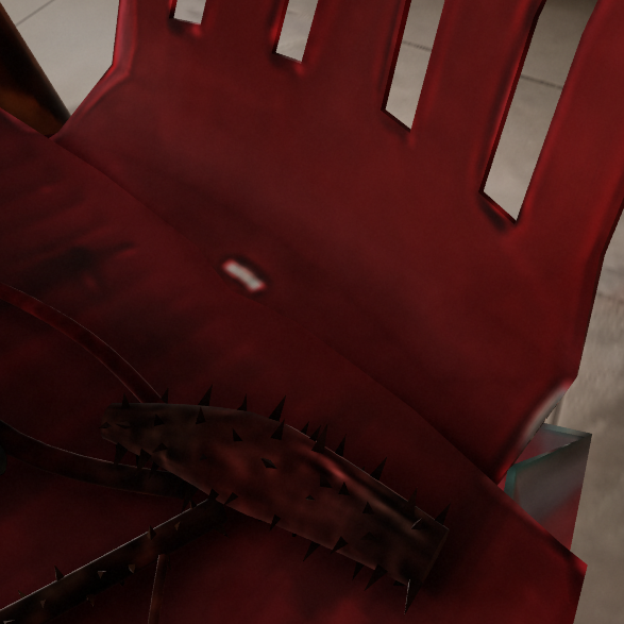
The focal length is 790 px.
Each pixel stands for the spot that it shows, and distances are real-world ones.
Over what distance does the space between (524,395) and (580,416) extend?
1.716 feet

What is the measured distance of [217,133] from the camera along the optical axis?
0.350 metres

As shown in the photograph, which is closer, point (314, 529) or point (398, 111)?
point (314, 529)

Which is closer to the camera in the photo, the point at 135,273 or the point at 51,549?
the point at 51,549

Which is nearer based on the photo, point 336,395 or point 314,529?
point 314,529

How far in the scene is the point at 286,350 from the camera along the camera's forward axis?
30.5cm

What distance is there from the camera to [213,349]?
305mm

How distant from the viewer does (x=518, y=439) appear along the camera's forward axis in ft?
0.894

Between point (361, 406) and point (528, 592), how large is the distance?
0.087m

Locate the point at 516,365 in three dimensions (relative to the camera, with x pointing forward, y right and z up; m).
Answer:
(0.280, 0.073, -0.019)

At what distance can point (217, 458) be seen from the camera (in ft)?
0.773

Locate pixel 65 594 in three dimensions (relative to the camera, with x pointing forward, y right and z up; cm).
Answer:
(22.2, -6.8, -7.8)

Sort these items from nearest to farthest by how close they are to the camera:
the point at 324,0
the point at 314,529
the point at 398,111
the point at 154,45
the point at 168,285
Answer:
1. the point at 314,529
2. the point at 324,0
3. the point at 168,285
4. the point at 154,45
5. the point at 398,111

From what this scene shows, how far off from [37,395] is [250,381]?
0.247 feet

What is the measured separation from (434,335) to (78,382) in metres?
0.132

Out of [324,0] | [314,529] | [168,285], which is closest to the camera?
[314,529]

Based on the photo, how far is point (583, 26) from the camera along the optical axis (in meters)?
1.318

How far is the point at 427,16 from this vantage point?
1.293 meters

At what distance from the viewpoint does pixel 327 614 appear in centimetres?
22.7

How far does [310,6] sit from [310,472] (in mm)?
1182

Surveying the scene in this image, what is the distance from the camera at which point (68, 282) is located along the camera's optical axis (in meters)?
0.321

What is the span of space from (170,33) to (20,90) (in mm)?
446

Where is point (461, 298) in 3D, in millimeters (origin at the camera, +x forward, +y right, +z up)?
(287, 55, 5)
